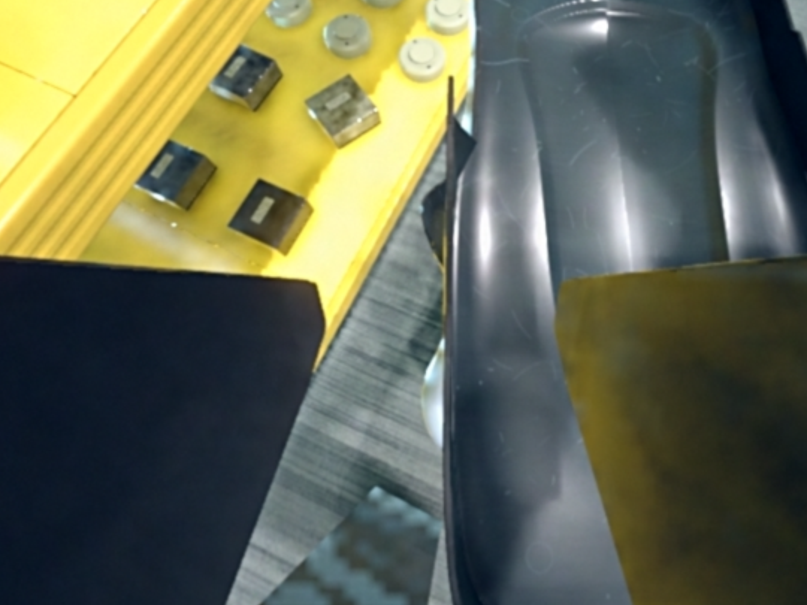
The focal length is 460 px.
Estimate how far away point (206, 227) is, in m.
0.82
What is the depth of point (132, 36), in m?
0.27
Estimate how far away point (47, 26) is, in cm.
27.2
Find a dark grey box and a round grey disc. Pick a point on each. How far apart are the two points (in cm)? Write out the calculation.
Dark grey box: pixel (344, 123), depth ≈ 82.6 cm
Round grey disc: pixel (450, 8), depth ≈ 91.8 cm
Gap in the image plane ≈ 31.5 cm
Depth gap = 91.8 - 82.6 = 9.2 cm
Total distance = √(gap in the image plane² + depth gap²) = √(31.5² + 9.2²) = 32.8 cm
